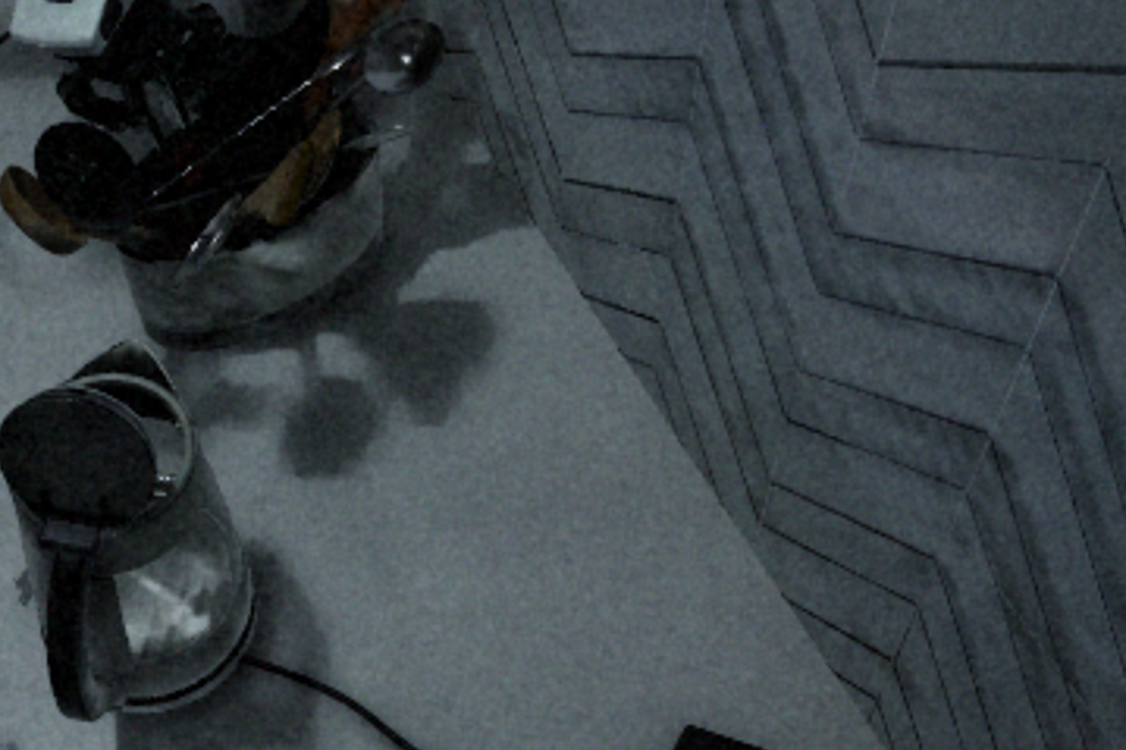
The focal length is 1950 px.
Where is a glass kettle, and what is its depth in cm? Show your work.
Position in the image: (174, 578)
Endpoints: (25, 560), (219, 491)
Span in pixels = sqrt((219 - 25)^2 + (560 - 491)^2) = 206 px
Physical span ≈ 13.3 cm
Distance from the camera = focal length * physical span / span in pixels = 1950 * 13.3 / 206 = 125.9 cm
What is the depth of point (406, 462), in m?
1.499
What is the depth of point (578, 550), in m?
1.449
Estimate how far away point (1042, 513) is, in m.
1.021
